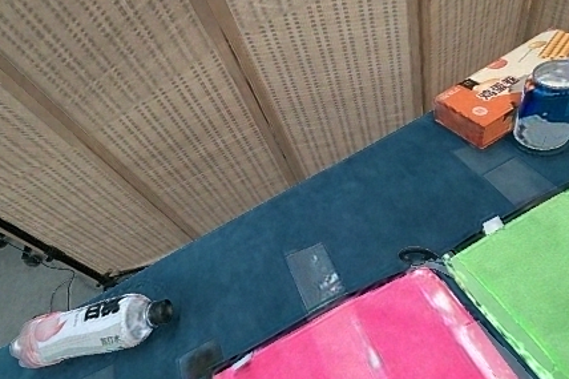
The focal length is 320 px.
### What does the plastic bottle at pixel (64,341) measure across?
Something like 5.8 centimetres.

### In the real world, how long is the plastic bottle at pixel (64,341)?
Approximately 18.5 centimetres.

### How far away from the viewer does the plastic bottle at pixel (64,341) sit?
39.4 centimetres, roughly.

